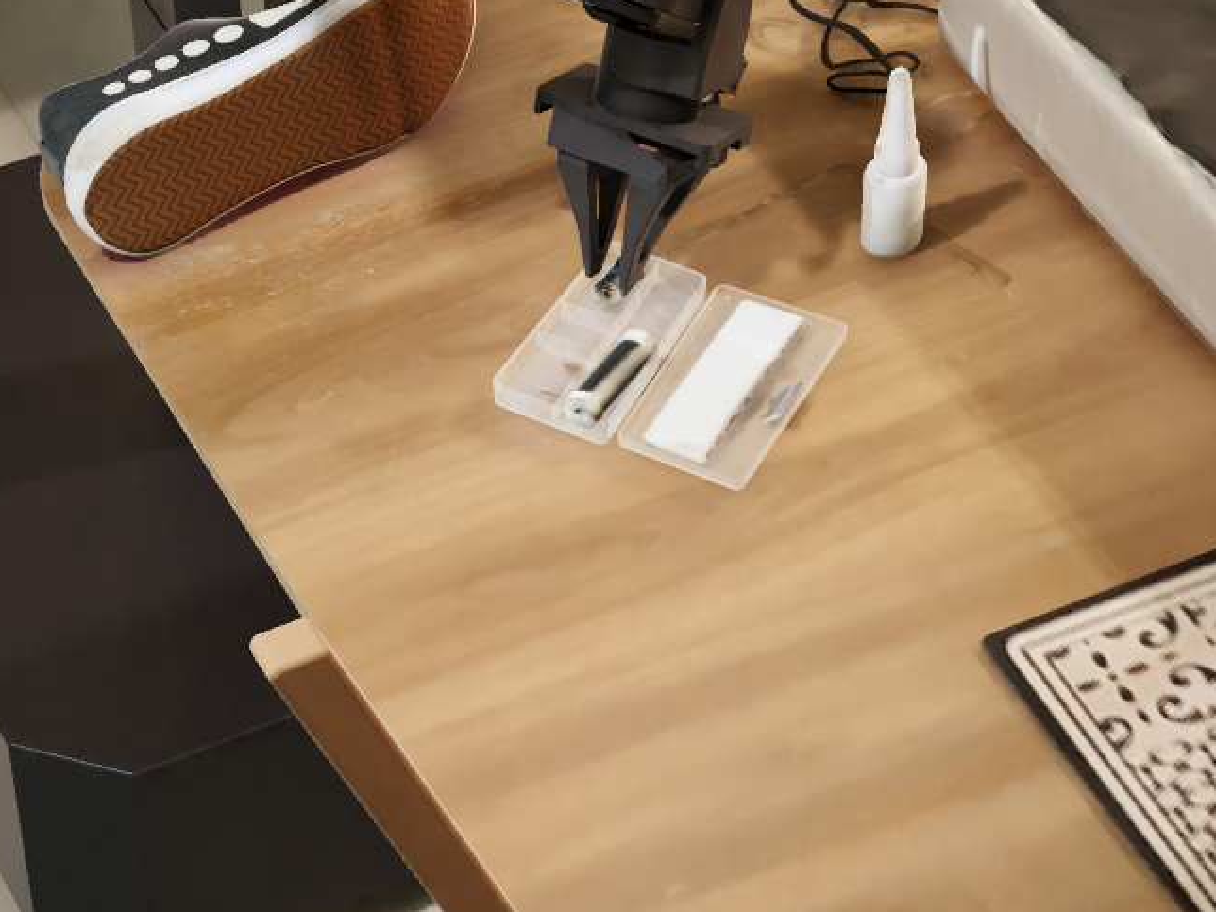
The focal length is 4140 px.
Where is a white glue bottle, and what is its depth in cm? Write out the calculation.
Location: (897, 202)
Edge pixels: (863, 204), (924, 206)
Size in the image = sqrt((924 - 863)^2 + (206 - 204)^2) = 61 px
Physical size: about 3.5 cm
Distance from the camera = focal length * physical size / size in the image = 4140 * 3.5 / 61 = 237.5 cm
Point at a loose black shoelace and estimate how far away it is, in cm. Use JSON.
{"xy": [894, 4], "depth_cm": 239.0}
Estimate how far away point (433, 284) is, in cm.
223.8
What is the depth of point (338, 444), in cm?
214.9
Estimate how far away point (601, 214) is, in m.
2.211
